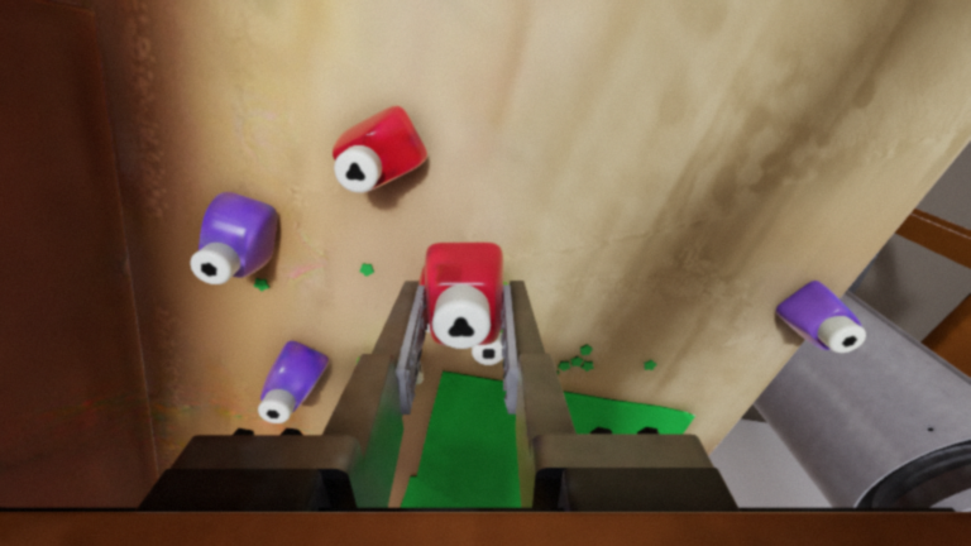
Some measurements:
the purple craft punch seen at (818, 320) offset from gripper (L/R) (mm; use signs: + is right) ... +164
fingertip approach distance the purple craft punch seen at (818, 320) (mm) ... 49
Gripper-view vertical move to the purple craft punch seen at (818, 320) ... down
